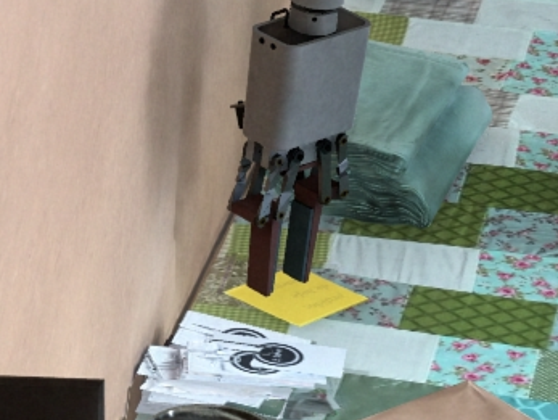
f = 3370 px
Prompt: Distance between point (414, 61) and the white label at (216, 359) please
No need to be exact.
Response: 54 cm

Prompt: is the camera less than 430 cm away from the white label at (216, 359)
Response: yes

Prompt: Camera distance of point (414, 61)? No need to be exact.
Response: 277 cm

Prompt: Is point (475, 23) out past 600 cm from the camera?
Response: no

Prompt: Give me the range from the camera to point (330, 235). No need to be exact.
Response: 259 cm

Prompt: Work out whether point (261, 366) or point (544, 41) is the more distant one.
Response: point (544, 41)

